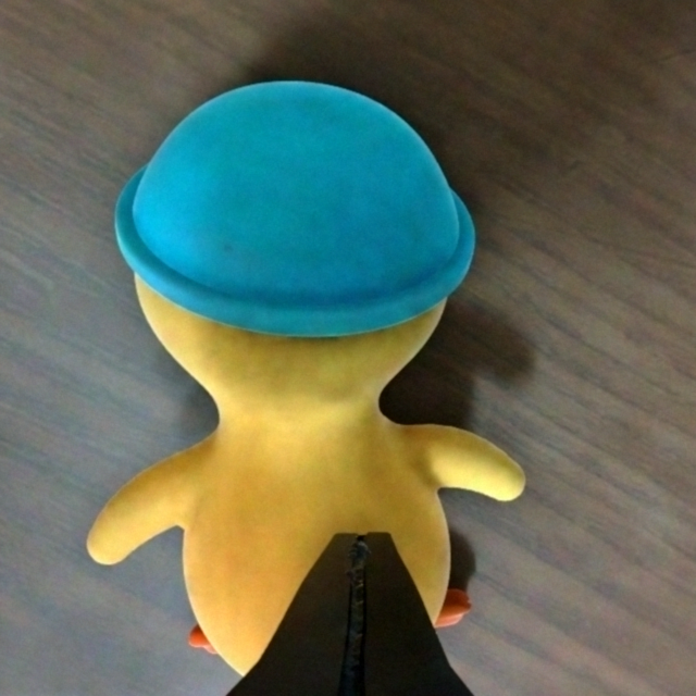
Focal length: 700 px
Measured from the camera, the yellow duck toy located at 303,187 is 86 mm away.
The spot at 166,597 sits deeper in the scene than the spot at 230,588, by 51 mm.
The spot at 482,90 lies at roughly 129 mm from the camera.
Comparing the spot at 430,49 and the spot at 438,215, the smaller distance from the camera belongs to the spot at 438,215.
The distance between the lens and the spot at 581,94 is 129 mm.
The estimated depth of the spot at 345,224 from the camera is 87 mm.
